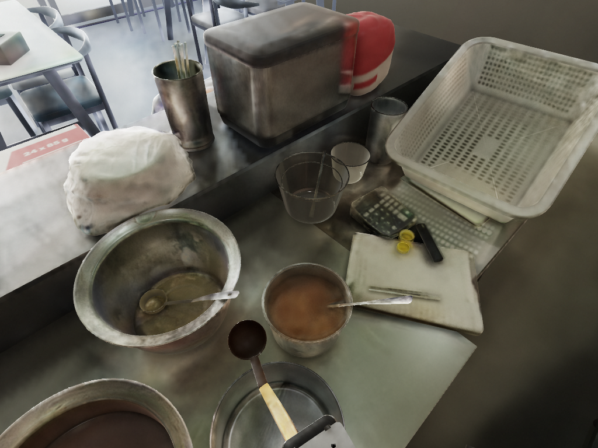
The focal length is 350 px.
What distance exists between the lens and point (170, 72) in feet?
2.557

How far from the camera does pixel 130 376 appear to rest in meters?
0.612

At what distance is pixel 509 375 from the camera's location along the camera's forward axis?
139.7 cm

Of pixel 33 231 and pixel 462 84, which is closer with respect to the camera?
pixel 33 231

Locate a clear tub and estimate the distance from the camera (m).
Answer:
[301, 180], 0.917 m

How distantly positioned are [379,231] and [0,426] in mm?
776

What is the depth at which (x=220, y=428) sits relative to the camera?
1.720ft

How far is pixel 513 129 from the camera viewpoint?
964 millimetres

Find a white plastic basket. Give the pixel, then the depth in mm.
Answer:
(532, 129), 950 mm

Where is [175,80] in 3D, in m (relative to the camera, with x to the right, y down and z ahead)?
(-0.247, -0.287, 0.701)

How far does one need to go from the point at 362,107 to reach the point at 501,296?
121.0 cm

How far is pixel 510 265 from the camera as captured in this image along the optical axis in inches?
69.48

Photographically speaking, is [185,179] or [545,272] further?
[545,272]

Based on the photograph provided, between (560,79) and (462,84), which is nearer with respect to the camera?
(560,79)

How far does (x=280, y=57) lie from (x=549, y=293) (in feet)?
5.522

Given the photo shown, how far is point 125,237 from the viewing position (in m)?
0.639

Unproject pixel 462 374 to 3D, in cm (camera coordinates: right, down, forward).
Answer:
(65.2, 60.1, 140.0)

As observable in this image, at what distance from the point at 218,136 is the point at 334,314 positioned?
530 mm

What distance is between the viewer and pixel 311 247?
0.810 metres

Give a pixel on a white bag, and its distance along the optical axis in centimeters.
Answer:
(119,159), 62.3 centimeters
